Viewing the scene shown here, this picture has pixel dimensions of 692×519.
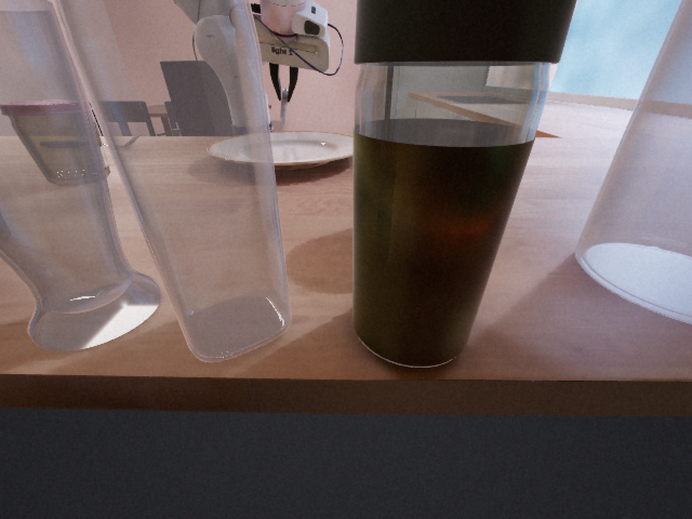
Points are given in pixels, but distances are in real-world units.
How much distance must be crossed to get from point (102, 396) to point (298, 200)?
248 mm

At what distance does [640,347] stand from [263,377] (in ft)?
0.66

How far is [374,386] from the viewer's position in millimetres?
147

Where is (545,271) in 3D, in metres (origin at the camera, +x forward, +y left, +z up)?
(0.223, -0.149, -0.009)

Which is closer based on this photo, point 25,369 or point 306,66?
point 25,369

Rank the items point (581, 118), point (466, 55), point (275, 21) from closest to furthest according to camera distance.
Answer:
1. point (466, 55)
2. point (275, 21)
3. point (581, 118)

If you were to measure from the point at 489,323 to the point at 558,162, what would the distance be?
465 millimetres

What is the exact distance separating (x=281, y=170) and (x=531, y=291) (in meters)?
0.37

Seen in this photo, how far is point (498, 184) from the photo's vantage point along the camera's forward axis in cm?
10.0

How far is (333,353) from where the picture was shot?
6.22 inches

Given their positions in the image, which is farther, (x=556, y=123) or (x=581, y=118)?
(x=581, y=118)

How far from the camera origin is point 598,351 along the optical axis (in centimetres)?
15.9

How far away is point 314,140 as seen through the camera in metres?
0.57

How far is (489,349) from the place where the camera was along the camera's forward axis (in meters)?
0.16

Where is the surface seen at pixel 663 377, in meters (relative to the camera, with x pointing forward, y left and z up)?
(0.146, -0.155, -0.058)

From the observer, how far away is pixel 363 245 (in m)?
0.13

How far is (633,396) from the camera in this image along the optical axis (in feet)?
0.49
